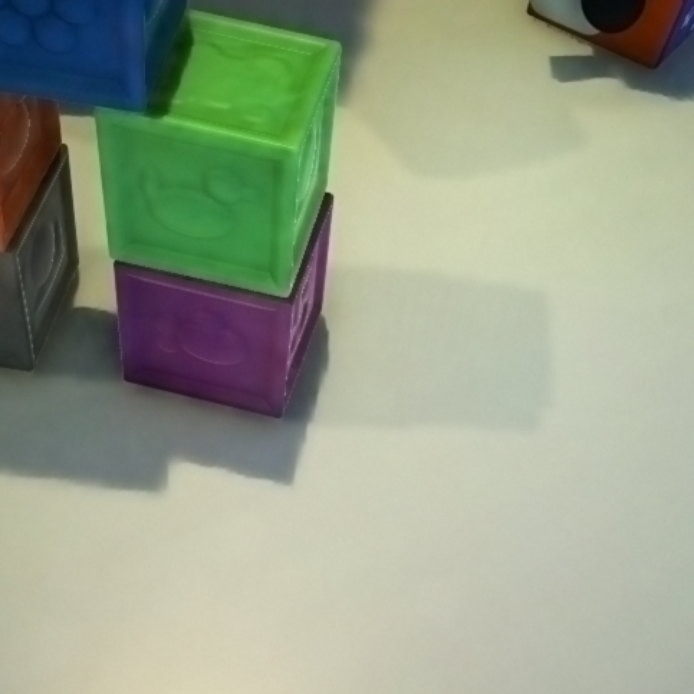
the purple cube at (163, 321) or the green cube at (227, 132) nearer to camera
The green cube.
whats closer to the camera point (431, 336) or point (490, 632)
Point (490, 632).
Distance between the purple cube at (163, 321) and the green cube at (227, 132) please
3.0 inches.
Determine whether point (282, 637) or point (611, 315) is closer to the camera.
Point (282, 637).
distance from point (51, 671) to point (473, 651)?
4.5 inches.
